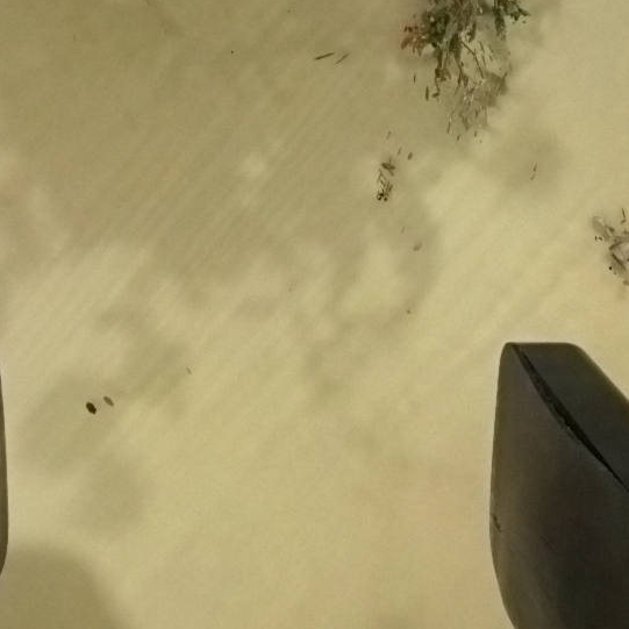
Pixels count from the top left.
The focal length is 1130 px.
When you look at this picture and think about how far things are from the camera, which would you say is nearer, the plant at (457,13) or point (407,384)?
plant at (457,13)
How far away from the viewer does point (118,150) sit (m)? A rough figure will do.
0.40
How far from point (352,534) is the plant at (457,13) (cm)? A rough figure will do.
19
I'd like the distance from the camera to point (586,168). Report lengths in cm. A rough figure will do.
41
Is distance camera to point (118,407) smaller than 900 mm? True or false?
True.
